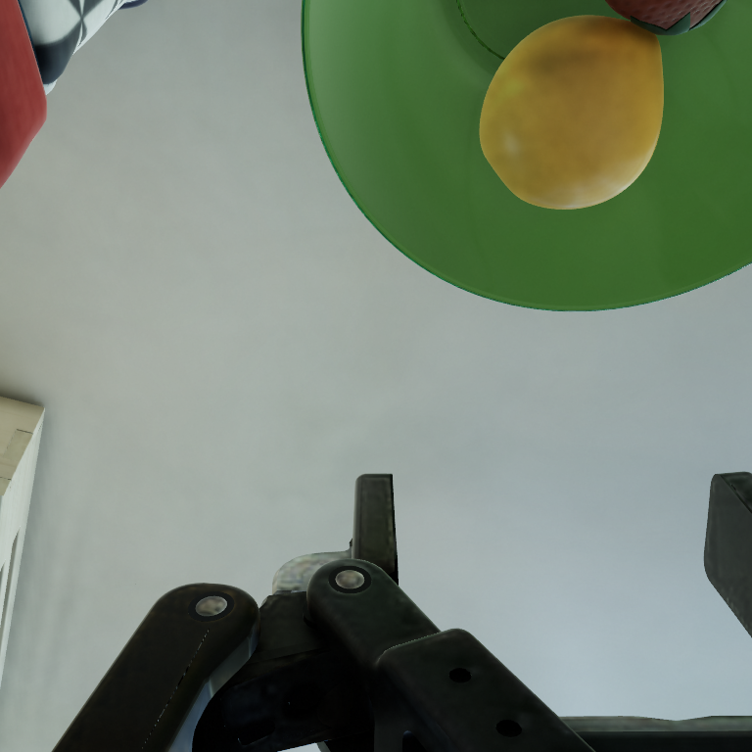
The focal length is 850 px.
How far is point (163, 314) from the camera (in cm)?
34.9
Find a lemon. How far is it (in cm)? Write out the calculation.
Pixel: (562, 93)
Edge pixels: (571, 16), (571, 209)
Span in pixels = 209 - 16 = 193 px
Real span ≈ 5.6 cm
Distance = focal length * real span / span in pixels = 850 * 5.6 / 193 = 24.7 cm
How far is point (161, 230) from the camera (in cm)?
32.6
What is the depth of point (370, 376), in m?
0.367
